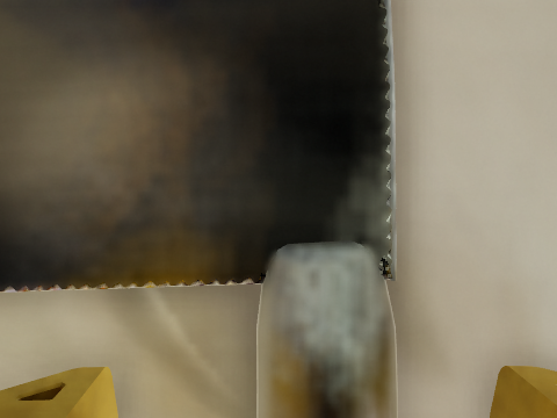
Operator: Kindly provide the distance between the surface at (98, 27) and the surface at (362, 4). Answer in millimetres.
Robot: 40 mm or so.
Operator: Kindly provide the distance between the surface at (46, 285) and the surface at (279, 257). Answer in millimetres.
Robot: 38 mm or so.
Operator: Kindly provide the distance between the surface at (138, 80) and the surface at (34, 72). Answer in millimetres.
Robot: 17 mm or so.
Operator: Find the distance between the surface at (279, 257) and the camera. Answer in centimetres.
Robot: Approximately 8.6 cm.
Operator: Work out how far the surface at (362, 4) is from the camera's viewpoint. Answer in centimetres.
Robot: 8.2 cm from the camera.
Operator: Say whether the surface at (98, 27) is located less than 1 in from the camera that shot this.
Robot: No
